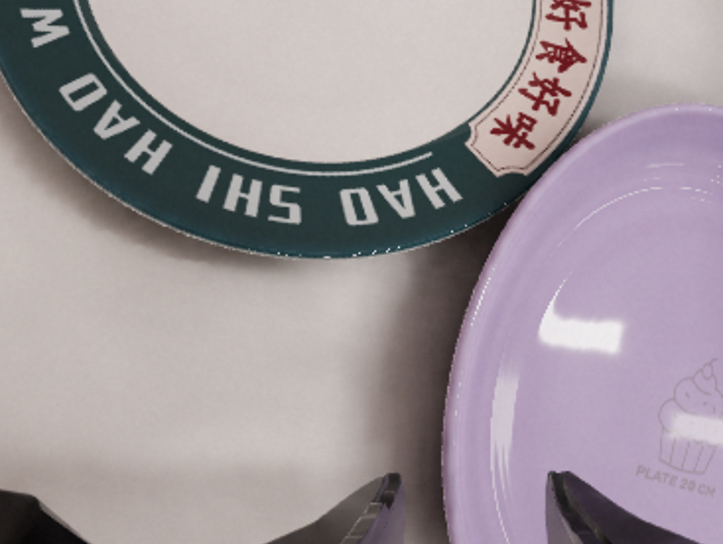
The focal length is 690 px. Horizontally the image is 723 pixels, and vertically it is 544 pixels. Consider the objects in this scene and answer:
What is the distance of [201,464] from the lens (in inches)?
6.38

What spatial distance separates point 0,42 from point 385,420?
133mm

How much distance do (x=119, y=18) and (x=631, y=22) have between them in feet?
0.542

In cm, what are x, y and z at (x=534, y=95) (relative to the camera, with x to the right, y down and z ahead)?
(4.8, -5.0, 18.6)

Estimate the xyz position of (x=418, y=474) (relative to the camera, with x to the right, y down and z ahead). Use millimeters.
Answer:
(15, 54, 179)

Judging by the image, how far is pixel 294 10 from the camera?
0.568 feet

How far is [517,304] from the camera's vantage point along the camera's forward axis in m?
0.183

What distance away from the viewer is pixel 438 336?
183mm

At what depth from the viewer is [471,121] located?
18.3 cm

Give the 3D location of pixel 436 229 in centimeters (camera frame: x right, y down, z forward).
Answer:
(1.8, -1.0, 16.6)

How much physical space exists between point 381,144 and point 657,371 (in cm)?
10.9

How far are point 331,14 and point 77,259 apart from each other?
9.1 cm

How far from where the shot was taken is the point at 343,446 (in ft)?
0.568

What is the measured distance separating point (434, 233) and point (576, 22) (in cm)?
8.4

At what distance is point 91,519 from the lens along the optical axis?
152mm

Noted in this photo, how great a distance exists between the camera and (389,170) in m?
0.174

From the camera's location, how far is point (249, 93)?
0.551ft
